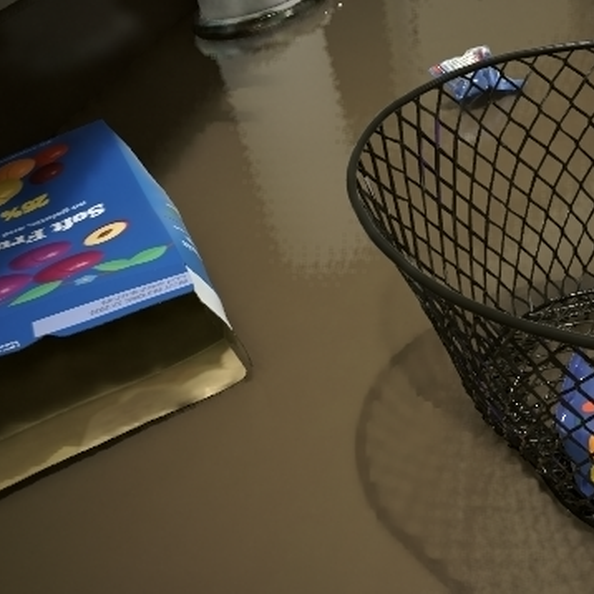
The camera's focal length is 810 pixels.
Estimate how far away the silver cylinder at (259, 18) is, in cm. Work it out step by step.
True size ≈ 13.6 cm
Edge pixels: (191, 27), (311, 12)
Apparent size = √((311 - 191)² + (27 - 12)²) = 121 px
Depth = focal length × true size / apparent size = 810 × 13.6 / 121 = 91.0 cm
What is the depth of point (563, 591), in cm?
25.0
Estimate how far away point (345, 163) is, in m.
0.546
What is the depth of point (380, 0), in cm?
87.1
